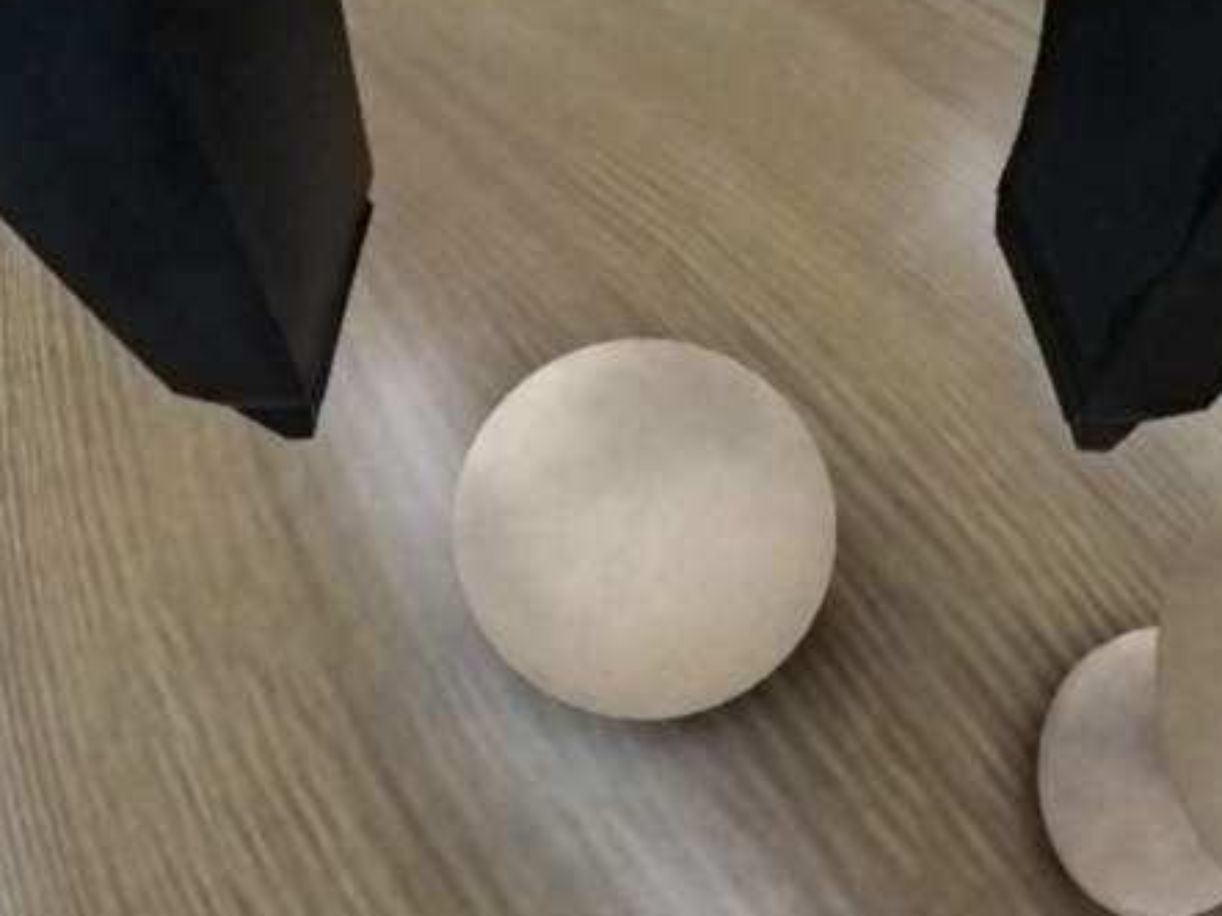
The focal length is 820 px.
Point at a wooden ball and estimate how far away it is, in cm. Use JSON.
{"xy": [699, 547], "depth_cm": 6.9}
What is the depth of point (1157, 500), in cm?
11.1
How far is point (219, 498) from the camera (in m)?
0.12
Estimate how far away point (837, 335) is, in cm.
13.2
